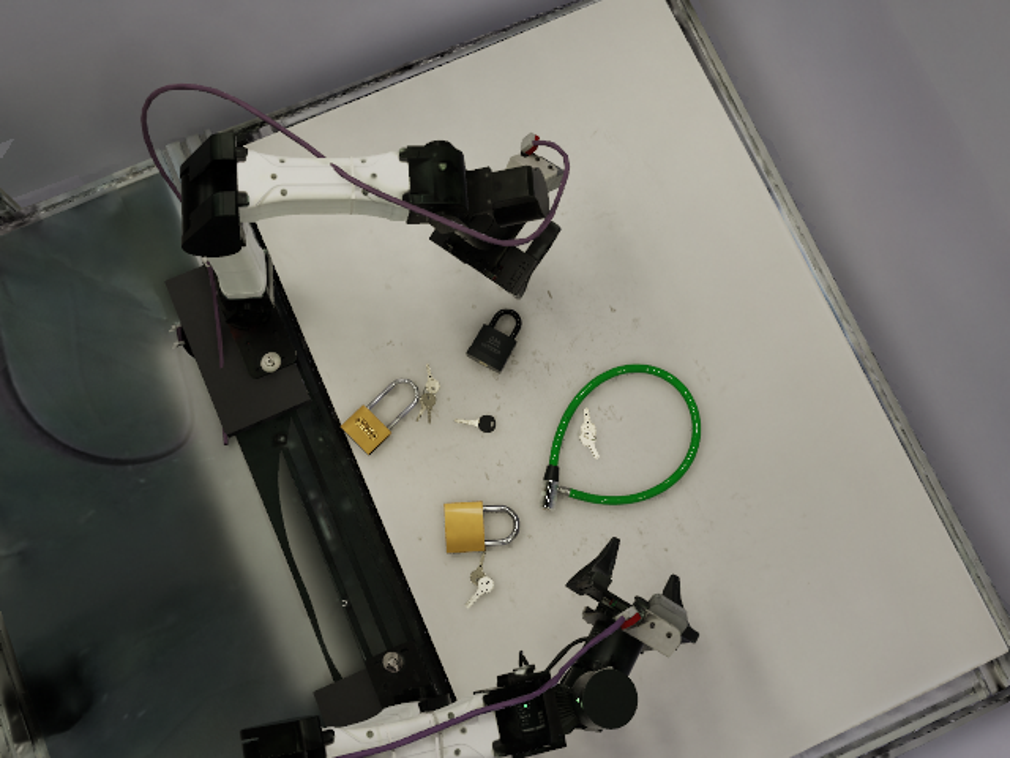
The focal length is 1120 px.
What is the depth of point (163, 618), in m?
1.514
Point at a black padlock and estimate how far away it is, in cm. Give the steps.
Position in the image: (496, 354)
Edges: (482, 364), (512, 309)
Span in the image = sqrt((512 - 482)^2 + (364 - 309)^2) = 63 px
Physical span: about 9.2 cm
Depth = focal length * physical span / span in the image = 1120 * 9.2 / 63 = 163.6 cm
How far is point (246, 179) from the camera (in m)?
1.155
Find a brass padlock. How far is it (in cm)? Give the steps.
Position in the image: (363, 424)
Edges: (353, 441), (415, 383)
Span in the image = sqrt((415 - 353)^2 + (441 - 383)^2) = 85 px
Physical span: about 11.8 cm
Depth = focal length * physical span / span in the image = 1120 * 11.8 / 85 = 155.5 cm
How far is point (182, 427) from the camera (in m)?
1.576
